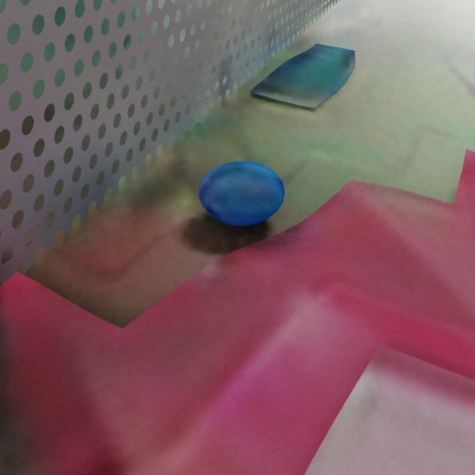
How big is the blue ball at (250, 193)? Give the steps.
Physical size ≈ 3.1 cm
Opposite edges: (198, 193), (284, 193)
Apparent size = 284 − 198 = 86 px
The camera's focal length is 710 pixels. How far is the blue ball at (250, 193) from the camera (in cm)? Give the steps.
Depth = focal length × physical size / apparent size = 710 × 3.1 / 86 = 25.6 cm
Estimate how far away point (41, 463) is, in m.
0.15
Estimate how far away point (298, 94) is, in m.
0.39
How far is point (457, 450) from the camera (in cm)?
15.7
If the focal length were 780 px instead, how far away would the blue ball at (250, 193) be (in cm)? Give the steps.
Depth = focal length × physical size / apparent size = 780 × 3.1 / 86 = 28.1 cm
